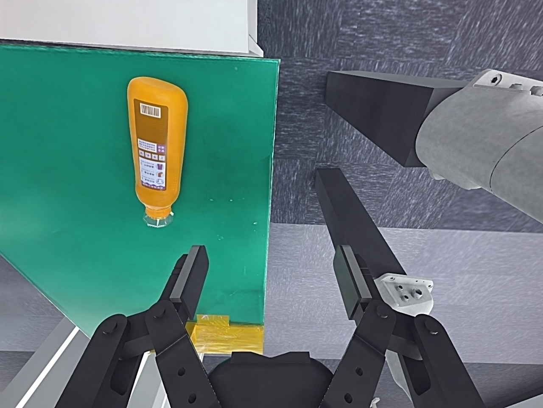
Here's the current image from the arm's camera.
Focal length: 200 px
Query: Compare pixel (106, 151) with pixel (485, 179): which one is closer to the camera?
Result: pixel (485, 179)
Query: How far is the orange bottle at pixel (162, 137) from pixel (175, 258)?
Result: approx. 40.4 centimeters
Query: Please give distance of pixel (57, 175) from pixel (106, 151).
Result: approx. 14.8 centimeters
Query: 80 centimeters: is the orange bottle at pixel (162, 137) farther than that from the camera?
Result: no
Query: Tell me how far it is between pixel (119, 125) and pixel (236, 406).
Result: approx. 48.5 centimeters
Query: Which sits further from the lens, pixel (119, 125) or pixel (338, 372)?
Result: pixel (119, 125)
